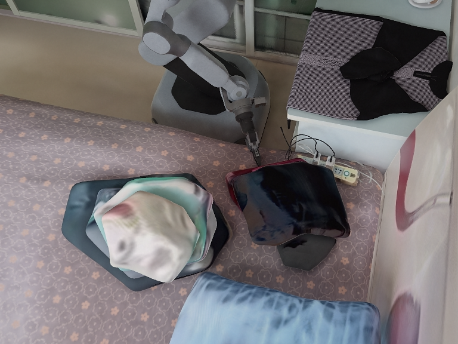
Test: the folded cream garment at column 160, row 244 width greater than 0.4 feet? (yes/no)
yes
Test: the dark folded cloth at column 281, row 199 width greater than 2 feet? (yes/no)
no
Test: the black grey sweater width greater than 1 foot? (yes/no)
yes
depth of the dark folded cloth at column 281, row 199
Roughly 5.2 feet.
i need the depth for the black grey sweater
The depth is 5.5 feet.
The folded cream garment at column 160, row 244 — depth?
4.4 feet, roughly.
